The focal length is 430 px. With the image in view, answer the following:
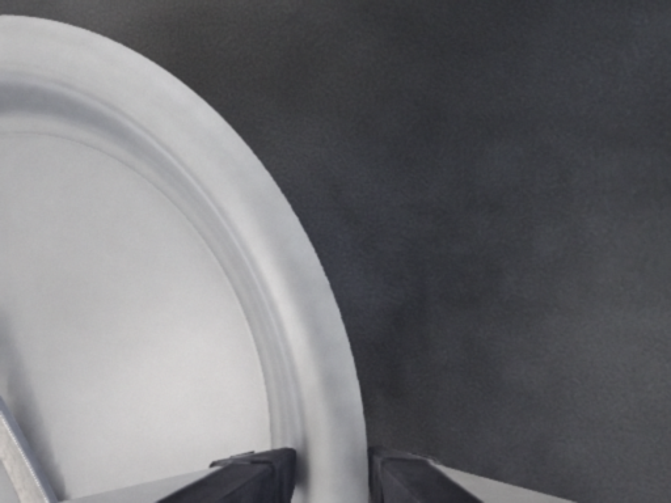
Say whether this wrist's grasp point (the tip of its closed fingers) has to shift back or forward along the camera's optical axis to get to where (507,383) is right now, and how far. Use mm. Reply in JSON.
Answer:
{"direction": "forward", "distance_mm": 46}

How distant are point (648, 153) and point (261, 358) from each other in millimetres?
149

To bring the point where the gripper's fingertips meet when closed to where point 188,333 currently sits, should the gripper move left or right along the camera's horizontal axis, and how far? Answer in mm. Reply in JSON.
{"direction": "left", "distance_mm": 46}

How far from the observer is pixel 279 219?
0.360 feet

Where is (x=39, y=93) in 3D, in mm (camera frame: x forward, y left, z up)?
(135, 93, 50)

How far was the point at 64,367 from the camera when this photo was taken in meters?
0.152

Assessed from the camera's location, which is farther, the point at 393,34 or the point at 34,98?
the point at 393,34

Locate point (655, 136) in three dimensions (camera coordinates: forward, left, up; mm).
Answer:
(150, -112, 40)

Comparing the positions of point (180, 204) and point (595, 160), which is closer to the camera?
point (180, 204)

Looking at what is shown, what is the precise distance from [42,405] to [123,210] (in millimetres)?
80

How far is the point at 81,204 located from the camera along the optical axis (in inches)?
5.73

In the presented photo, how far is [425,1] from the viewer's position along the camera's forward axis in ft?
0.545

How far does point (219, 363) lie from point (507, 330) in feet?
0.352

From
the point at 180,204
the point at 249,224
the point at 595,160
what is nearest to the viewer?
the point at 249,224

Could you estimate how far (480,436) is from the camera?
170mm

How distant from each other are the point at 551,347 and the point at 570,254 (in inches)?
1.41

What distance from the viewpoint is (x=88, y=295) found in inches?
5.79

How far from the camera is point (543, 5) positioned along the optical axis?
6.14 inches

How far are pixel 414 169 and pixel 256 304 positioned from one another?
0.278ft

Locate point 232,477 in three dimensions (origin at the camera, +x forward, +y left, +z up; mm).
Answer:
(79, 19, -42)

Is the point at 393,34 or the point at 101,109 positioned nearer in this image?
the point at 101,109

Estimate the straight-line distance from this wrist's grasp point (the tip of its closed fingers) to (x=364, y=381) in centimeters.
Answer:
6.1

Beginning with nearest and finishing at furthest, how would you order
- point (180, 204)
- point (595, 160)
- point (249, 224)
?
1. point (249, 224)
2. point (180, 204)
3. point (595, 160)

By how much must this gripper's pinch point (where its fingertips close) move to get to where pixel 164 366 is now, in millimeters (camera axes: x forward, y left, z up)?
(20, 55, 20)

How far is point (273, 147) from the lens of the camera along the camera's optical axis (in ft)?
0.607

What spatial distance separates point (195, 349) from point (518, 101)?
0.473ft

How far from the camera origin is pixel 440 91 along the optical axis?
0.166 metres
